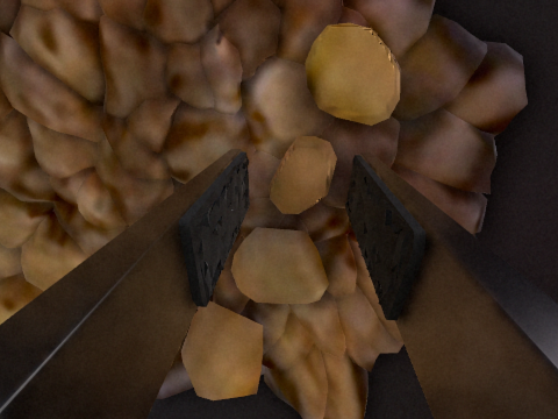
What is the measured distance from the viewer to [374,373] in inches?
4.42

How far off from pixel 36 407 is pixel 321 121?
3.83 inches

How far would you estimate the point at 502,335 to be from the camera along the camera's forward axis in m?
0.025

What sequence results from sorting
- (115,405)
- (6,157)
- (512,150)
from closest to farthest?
(115,405)
(512,150)
(6,157)

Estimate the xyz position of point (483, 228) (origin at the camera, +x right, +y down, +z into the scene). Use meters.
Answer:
(0.079, 0.007, 0.091)

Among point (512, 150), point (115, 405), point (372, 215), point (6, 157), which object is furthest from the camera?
point (6, 157)

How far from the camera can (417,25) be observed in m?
0.076

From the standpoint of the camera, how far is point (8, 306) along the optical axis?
0.403 ft

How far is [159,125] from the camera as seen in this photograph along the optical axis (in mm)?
98

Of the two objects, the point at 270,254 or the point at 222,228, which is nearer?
the point at 222,228

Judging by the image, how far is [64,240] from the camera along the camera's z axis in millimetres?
123

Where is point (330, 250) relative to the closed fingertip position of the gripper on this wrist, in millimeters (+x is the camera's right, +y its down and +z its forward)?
(17, 30, 19)

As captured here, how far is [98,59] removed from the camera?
9.8cm

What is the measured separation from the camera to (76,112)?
0.102 m

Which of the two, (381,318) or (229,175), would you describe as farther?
(381,318)

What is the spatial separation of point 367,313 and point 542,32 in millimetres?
114

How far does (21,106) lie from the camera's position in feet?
0.333

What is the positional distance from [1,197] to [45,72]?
0.064 meters

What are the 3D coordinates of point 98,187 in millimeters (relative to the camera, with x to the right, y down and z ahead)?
(-84, -10, 112)

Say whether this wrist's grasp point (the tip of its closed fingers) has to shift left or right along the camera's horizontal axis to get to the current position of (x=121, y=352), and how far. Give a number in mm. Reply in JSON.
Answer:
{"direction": "left", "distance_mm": 27}

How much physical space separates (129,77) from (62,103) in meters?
0.034

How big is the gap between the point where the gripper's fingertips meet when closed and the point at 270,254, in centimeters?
3.1

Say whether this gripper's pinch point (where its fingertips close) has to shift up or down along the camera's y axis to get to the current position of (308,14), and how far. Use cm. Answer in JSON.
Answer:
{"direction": "up", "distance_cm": 5.6}

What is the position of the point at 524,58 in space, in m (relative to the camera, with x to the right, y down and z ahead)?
(0.079, -0.049, 0.076)
